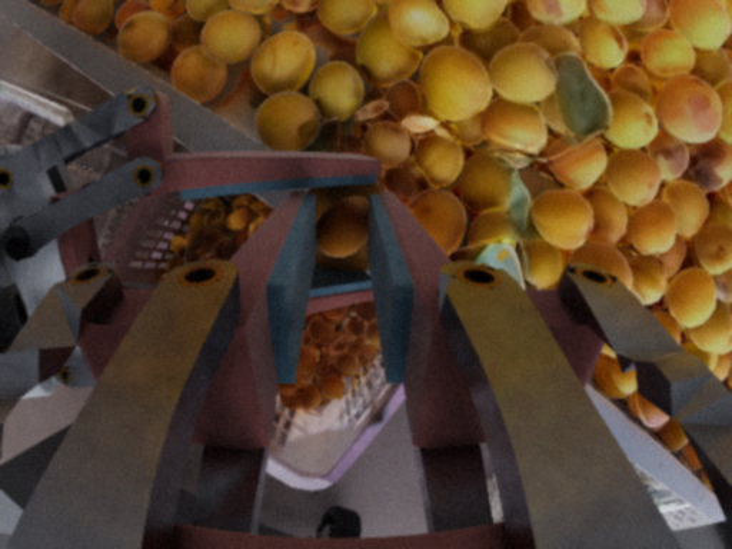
I'm trying to figure out if the apricot at x=146, y=45 or pixel x=328, y=332 is closer to the camera. Which? -> the apricot at x=146, y=45
camera to pixel x=721, y=119 distance pls -> 4.3 inches
What's the distance to pixel x=584, y=93 from the camera position? -> 5.6 inches
quick check: pixel x=478, y=160 or pixel x=279, y=491 closer to cam? -> pixel x=478, y=160
Quick one: depth of pixel x=711, y=242? -> 5.7 inches
For this image, determine the depth of pixel x=345, y=478. -> 24.2 inches
